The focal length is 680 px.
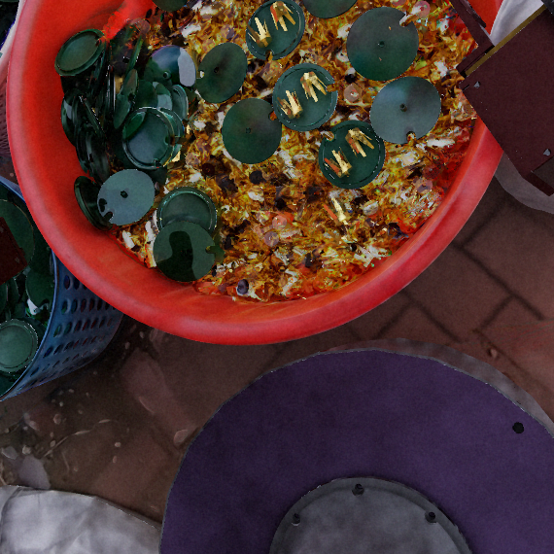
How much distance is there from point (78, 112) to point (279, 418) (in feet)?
1.545

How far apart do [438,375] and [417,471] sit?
11.6 cm

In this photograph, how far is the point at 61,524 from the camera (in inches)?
50.04

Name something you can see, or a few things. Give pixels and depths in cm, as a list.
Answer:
- green plastic disc (374, 30): 72.7 cm
- blue plastic basket (97, 312): 113.6 cm

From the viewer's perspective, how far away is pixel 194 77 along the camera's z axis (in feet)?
2.769

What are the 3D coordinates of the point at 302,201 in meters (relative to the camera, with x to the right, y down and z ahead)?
(0.030, -0.090, 0.803)

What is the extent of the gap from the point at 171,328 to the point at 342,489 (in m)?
0.287

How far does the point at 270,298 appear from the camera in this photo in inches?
31.40

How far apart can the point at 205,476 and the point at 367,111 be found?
0.502 meters

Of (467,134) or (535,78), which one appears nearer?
(535,78)

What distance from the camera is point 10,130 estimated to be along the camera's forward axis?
82.5 centimetres

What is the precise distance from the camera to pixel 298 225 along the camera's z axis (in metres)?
0.806

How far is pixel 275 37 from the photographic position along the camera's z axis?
2.590 ft

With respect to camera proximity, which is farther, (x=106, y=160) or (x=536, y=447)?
(x=106, y=160)

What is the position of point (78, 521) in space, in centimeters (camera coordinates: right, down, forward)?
(-36.9, 45.4, 126.4)

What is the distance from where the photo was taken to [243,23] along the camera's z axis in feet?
2.730

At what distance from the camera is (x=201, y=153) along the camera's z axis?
0.838 meters

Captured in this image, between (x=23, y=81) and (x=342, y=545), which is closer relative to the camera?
(x=342, y=545)
